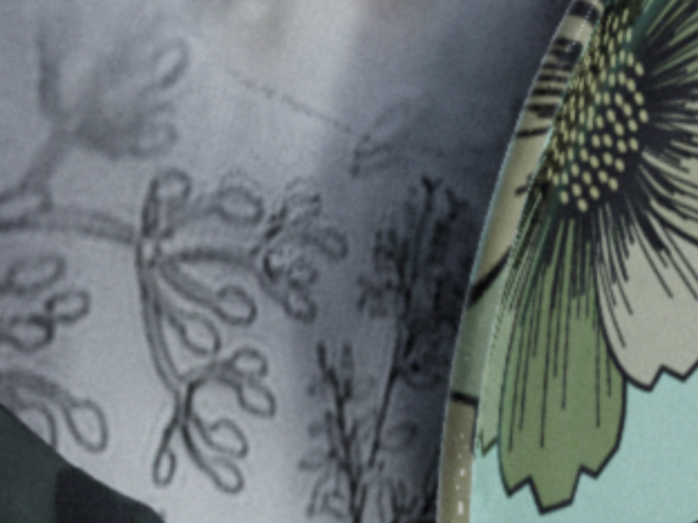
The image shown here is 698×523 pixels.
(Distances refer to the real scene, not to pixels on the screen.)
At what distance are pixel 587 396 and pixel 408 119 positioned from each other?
42 mm

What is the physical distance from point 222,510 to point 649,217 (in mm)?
67

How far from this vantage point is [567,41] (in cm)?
11.4

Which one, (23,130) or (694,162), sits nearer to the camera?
(23,130)

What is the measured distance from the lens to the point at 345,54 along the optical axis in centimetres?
13.9

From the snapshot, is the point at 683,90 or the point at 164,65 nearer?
the point at 164,65

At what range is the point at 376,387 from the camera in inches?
5.67

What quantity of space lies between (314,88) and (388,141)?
1.2cm

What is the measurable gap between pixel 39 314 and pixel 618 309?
2.87 inches

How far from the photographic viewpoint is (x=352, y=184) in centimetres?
14.1

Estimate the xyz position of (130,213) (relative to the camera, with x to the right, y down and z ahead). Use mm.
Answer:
(-24, -5, 129)

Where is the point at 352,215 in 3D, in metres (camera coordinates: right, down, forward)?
(0.000, -0.006, 0.141)

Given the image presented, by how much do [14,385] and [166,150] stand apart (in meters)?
0.030

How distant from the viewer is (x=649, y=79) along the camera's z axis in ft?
0.477

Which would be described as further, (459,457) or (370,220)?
(370,220)

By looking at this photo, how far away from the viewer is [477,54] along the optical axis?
0.148 meters

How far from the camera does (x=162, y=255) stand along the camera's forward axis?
0.430 ft

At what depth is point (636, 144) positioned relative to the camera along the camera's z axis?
0.146 metres

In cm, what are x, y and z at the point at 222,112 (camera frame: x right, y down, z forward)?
(-1.4, -1.7, 13.3)

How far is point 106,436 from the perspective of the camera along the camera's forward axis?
12.9 centimetres

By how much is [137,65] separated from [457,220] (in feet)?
0.146
